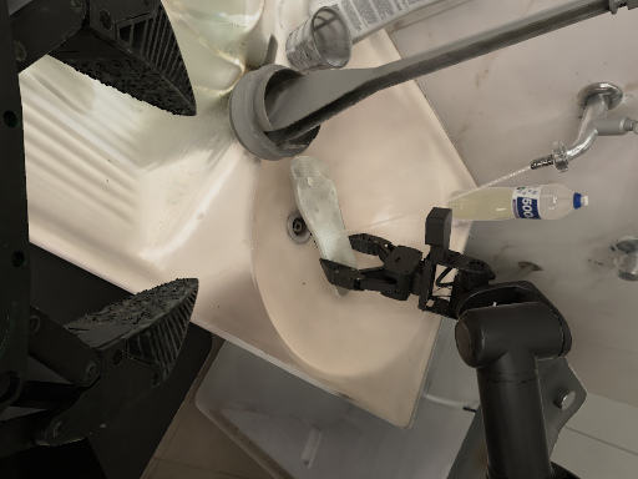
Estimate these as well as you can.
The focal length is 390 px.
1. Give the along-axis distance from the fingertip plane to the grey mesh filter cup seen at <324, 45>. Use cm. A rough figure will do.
31 centimeters
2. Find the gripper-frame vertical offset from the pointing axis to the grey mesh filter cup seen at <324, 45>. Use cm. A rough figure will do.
20 centimeters up
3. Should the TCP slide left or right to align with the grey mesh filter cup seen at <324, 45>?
Right
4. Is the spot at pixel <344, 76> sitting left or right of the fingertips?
Right
